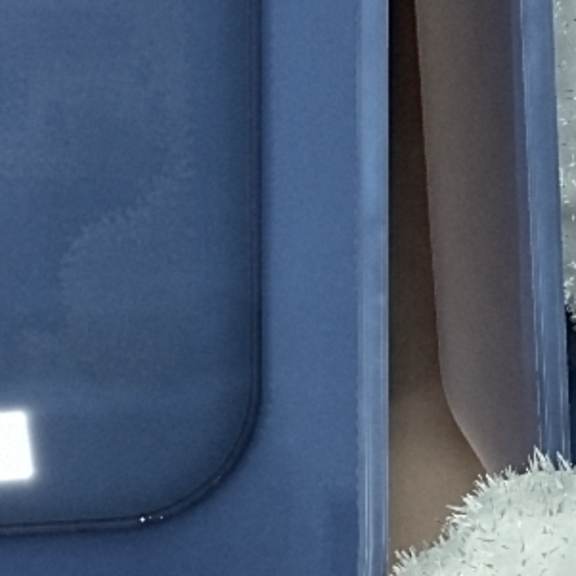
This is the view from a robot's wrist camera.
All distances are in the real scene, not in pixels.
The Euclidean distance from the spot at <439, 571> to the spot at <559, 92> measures 11.6 cm.
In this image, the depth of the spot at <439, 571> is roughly 11.0 cm.
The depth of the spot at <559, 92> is 21.0 cm.
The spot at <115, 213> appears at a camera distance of 23.7 cm.
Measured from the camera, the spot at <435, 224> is 24.3 cm away.
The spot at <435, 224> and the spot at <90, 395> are 6.7 cm apart.
